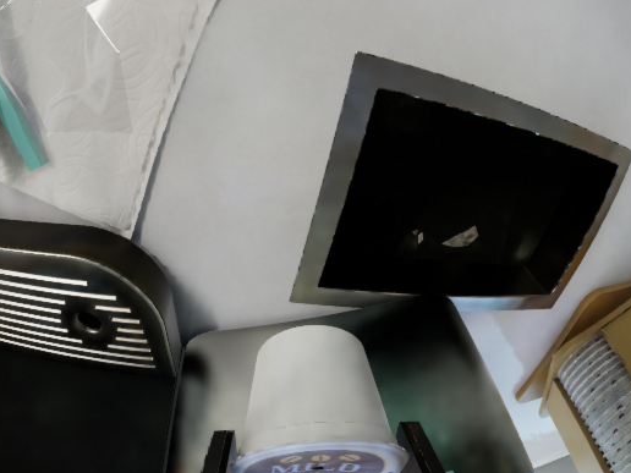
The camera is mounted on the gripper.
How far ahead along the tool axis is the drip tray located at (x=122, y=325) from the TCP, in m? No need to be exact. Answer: 0.13 meters.
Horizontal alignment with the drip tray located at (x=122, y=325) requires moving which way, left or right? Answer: Left.
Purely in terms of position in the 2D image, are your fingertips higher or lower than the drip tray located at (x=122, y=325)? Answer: Lower.
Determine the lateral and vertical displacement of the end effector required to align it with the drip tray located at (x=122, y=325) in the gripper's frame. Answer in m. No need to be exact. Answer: Left: 0.12 meters / down: 0.03 meters.
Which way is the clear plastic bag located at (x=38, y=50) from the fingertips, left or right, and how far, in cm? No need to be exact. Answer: Left: 13 centimeters.
